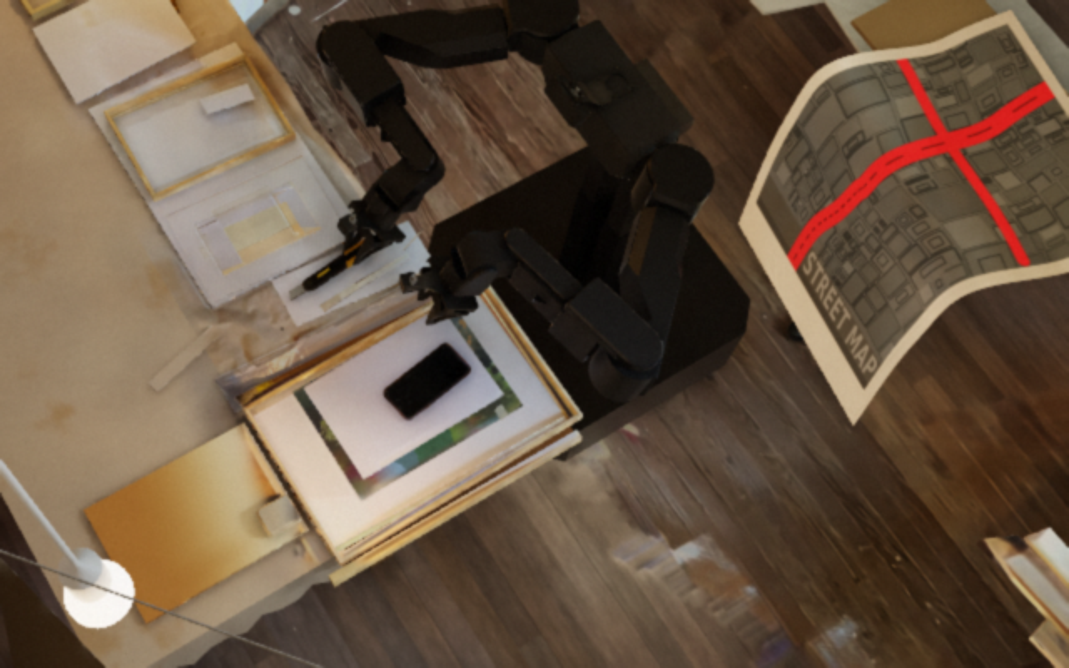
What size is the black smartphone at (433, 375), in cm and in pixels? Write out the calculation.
Actual size ≈ 14.9 cm
Opposite edges: (394, 407), (459, 355)
Size in pixels = √((459 - 394)² + (407 - 355)²) = 83 px
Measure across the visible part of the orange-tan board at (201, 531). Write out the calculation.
Actual size ≈ 22.1 cm
Opposite edges: (164, 466), (228, 577)
Size in pixels = √((228 - 164)² + (577 - 466)²) = 128 px
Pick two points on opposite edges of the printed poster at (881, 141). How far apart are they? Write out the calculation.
Actual size ≈ 60.8 cm
Opposite edges: (830, 62), (978, 288)
Size in pixels = √((978 - 830)² + (288 - 62)²) = 270 px
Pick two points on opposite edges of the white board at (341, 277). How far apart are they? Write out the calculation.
Actual size ≈ 27.7 cm
Opposite edges: (284, 303), (422, 243)
Size in pixels = √((422 - 284)² + (303 - 243)²) = 150 px
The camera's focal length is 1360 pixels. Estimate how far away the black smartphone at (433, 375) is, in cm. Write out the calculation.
Depth = focal length · actual size / size in pixels = 1360 · 14.9 / 83 = 244.1 cm
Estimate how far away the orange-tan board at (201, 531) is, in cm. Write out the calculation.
Depth = focal length · actual size / size in pixels = 1360 · 22.1 / 128 = 234.8 cm
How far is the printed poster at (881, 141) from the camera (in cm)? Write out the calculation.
Depth = focal length · actual size / size in pixels = 1360 · 60.8 / 270 = 306.3 cm
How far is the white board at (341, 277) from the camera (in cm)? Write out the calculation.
Depth = focal length · actual size / size in pixels = 1360 · 27.7 / 150 = 251.1 cm
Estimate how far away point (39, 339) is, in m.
2.365
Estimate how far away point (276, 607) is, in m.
2.330
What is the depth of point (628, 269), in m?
2.247
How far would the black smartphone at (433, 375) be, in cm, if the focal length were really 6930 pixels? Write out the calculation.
Depth = focal length · actual size / size in pixels = 6930 · 14.9 / 83 = 1244.1 cm
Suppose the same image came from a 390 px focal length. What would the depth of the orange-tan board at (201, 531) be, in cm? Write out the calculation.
Depth = focal length · actual size / size in pixels = 390 · 22.1 / 128 = 67.3 cm
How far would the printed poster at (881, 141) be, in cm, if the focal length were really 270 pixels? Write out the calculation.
Depth = focal length · actual size / size in pixels = 270 · 60.8 / 270 = 60.8 cm
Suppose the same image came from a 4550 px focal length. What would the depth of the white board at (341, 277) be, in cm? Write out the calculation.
Depth = focal length · actual size / size in pixels = 4550 · 27.7 / 150 = 840.2 cm
